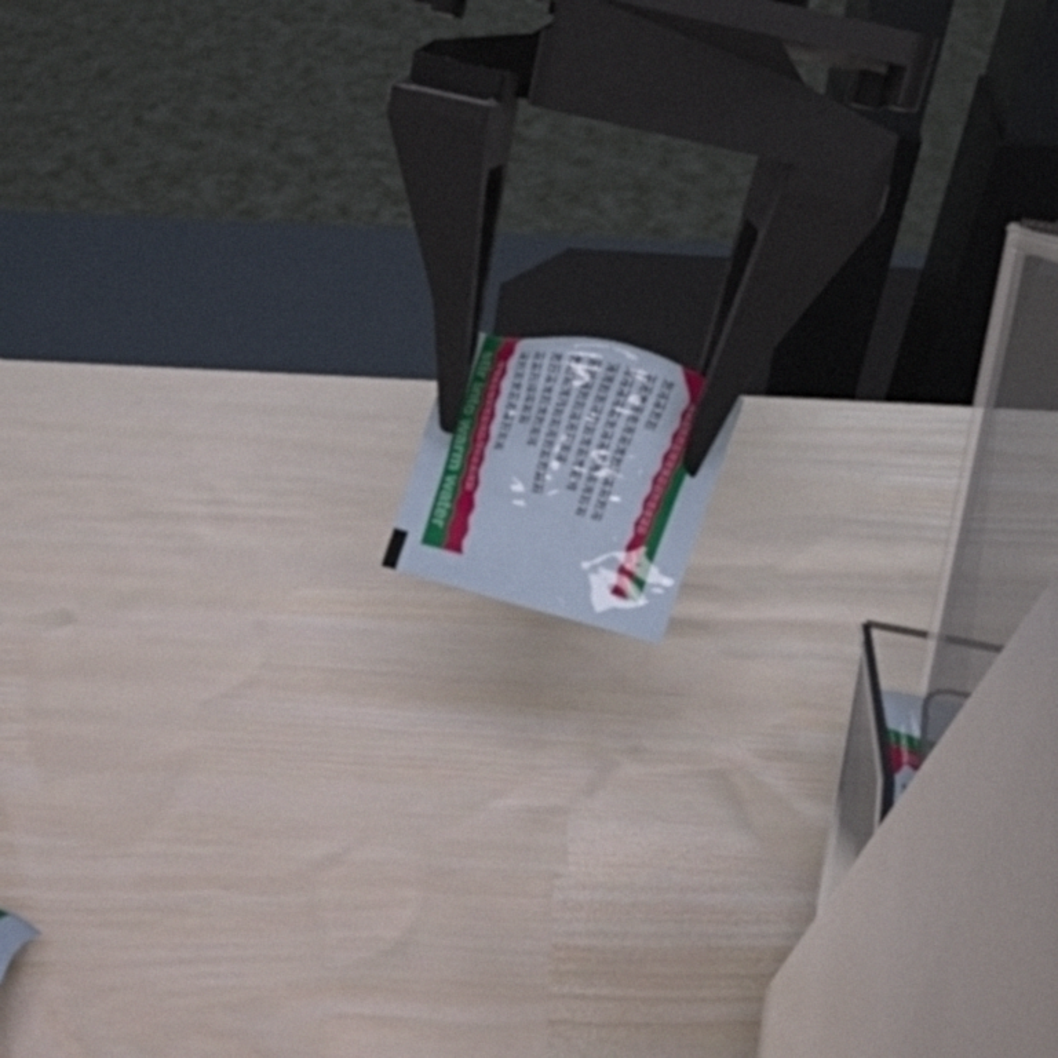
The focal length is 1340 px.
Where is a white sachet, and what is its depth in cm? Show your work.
Pixel: (529, 462)
Edge pixels: (424, 430), (702, 519)
Apparent size = sqrt((702 - 424)^2 + (519 - 430)^2) = 292 px
Actual size ≈ 6.8 cm
Depth = focal length * actual size / apparent size = 1340 * 6.8 / 292 = 31.2 cm
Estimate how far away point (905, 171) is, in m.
0.814
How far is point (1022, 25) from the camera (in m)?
0.770
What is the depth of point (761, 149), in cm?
25.6
